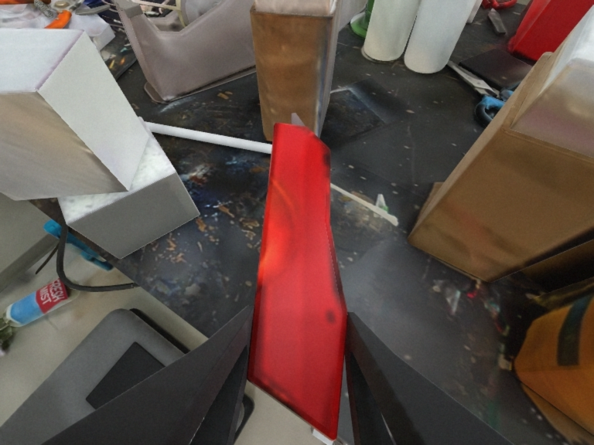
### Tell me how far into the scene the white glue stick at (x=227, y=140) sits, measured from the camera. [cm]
30.0 centimetres

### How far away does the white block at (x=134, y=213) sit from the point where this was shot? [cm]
20.9 centimetres

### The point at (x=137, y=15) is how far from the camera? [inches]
10.7 inches

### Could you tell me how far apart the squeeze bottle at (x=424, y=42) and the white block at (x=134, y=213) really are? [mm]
401 millimetres

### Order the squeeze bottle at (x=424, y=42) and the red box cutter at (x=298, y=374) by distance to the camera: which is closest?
the red box cutter

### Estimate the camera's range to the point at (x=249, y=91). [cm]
36.1 centimetres

